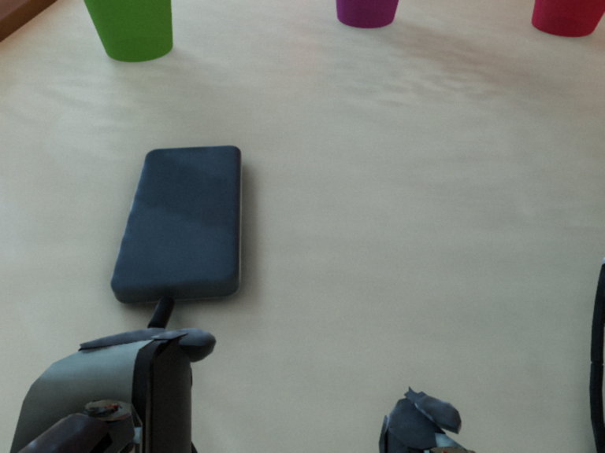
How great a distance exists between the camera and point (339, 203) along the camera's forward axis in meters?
0.258

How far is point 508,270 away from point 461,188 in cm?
6.3

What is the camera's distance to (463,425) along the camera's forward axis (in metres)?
0.167

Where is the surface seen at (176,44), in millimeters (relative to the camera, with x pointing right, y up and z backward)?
(-113, 164, -421)

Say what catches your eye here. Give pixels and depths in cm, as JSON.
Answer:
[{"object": "dark power bank", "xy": [188, 206], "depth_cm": 23.7}]

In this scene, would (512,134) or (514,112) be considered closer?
(512,134)

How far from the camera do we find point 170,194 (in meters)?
0.244

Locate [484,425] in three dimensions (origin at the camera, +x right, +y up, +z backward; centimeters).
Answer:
(6.5, -7.1, -16.7)

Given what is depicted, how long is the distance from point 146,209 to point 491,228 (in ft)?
0.580

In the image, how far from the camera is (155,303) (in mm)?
206

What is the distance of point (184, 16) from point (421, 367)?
427 millimetres

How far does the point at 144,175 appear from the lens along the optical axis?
0.840ft

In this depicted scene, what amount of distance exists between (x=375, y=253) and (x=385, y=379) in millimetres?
67

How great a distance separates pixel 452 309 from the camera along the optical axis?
0.673ft

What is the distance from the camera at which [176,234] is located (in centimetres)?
22.2

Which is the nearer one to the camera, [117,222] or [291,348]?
[291,348]

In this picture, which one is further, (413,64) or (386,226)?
(413,64)

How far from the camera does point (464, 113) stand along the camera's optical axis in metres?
0.332
